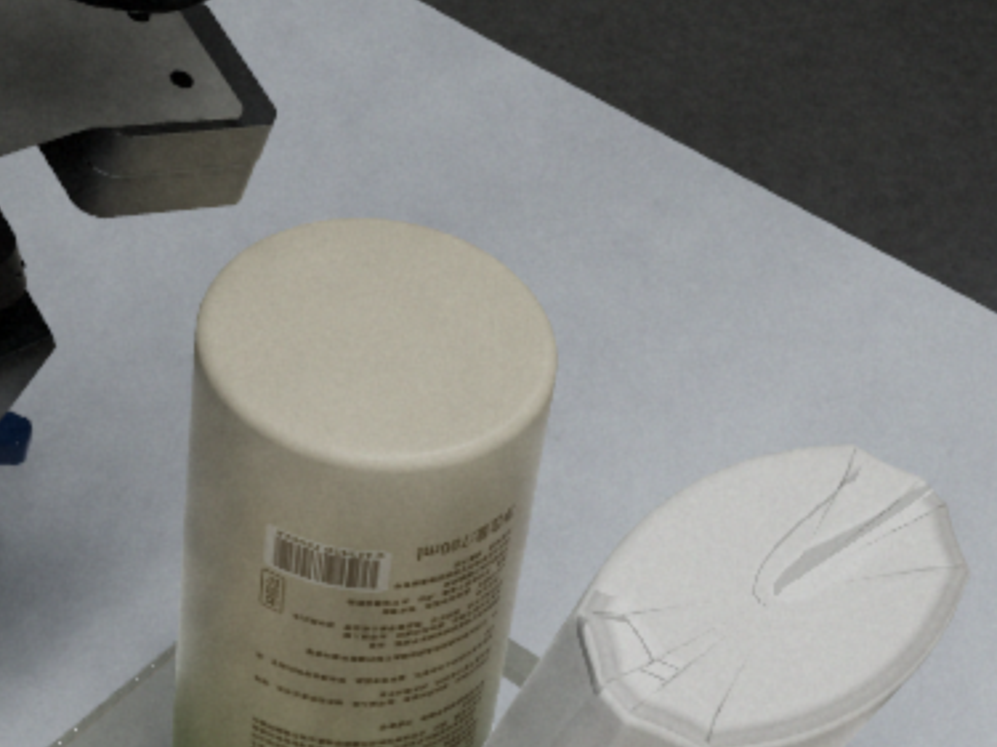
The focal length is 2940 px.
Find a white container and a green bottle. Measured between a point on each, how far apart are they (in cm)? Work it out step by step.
White container: pixel (610, 716), depth ~ 54.9 cm
Green bottle: pixel (373, 344), depth ~ 62.7 cm
Gap across the image ~ 9.5 cm
Depth gap = 62.7 - 54.9 = 7.8 cm
Total distance = sqrt(gap across the image**2 + depth gap**2) = sqrt(9.5**2 + 7.8**2) = 12.3 cm
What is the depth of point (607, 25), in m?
2.014
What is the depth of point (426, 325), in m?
0.633
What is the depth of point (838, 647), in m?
0.577
